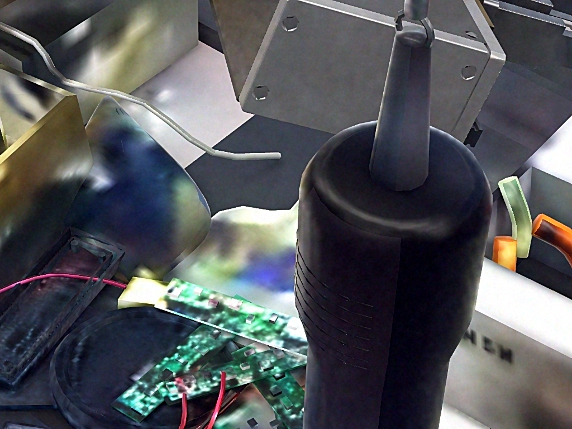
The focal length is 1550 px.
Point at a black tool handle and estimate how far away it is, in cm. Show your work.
Position in the image: (414, 277)
Edges: (298, 211), (490, 220)
Span in the image = sqrt((490 - 298)^2 + (220 - 211)^2) = 192 px
Real span ≈ 5.1 cm
Depth = focal length * real span / span in the image = 1550 * 5.1 / 192 = 41.2 cm
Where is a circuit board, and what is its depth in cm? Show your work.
Position in the image: (206, 381)
Edges: (162, 395), (295, 354)
Span in the image = sqrt((295 - 162)^2 + (395 - 354)^2) = 139 px
Real span ≈ 7.5 cm
Depth = focal length * real span / span in the image = 1550 * 7.5 / 139 = 83.6 cm
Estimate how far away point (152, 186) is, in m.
0.890
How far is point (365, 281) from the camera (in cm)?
40.6
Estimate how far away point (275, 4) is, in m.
0.480
